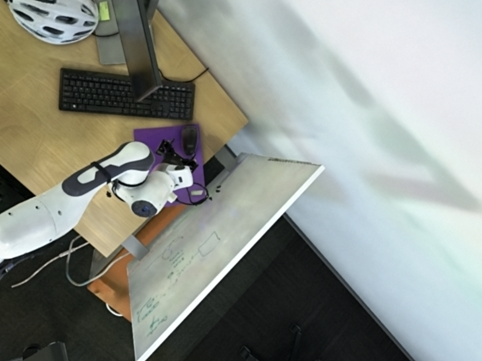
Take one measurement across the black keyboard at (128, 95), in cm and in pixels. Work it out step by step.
Actual span: about 44.8 cm
Edge pixels: (59, 89), (194, 101)
Span in pixels = sqrt((194 - 59)^2 + (101 - 89)^2) = 136 px
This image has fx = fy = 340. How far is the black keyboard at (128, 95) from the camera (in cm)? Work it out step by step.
Depth = focal length * actual span / span in pixels = 340 * 44.8 / 136 = 112.0 cm
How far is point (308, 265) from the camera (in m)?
2.38
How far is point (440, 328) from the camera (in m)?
1.54
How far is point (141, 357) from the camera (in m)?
0.79
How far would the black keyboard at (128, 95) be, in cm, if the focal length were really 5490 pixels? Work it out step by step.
Depth = focal length * actual span / span in pixels = 5490 * 44.8 / 136 = 1808.5 cm
